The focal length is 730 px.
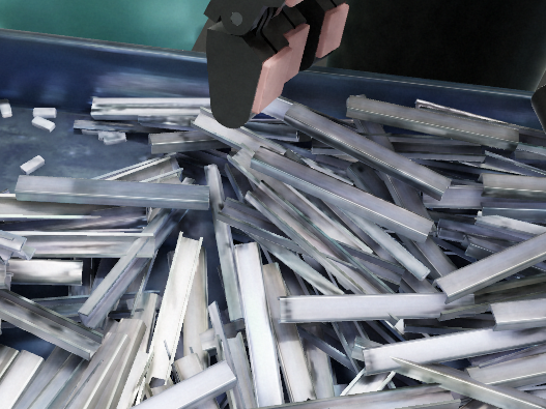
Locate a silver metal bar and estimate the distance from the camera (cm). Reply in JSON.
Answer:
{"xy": [442, 121], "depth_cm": 32.6}

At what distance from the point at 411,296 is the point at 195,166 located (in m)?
0.135

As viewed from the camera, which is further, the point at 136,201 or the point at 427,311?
the point at 136,201

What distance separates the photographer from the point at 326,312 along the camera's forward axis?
270 mm

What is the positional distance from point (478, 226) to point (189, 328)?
5.13 inches

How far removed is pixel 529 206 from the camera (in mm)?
310

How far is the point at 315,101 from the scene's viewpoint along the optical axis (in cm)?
35.9

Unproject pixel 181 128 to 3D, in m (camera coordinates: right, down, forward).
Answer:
(-0.044, -0.037, 0.358)

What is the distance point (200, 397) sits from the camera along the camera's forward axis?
25.3cm

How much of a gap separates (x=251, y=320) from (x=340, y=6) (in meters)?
0.134

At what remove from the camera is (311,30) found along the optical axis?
0.961ft

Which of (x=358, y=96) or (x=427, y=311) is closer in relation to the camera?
(x=427, y=311)

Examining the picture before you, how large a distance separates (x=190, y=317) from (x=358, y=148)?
0.101 metres

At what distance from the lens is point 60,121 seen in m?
0.373

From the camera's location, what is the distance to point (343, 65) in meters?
0.548

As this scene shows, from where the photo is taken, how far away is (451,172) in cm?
34.8

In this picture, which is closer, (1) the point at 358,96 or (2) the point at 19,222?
(2) the point at 19,222

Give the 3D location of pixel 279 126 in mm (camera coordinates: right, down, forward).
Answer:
(3, -37, 345)
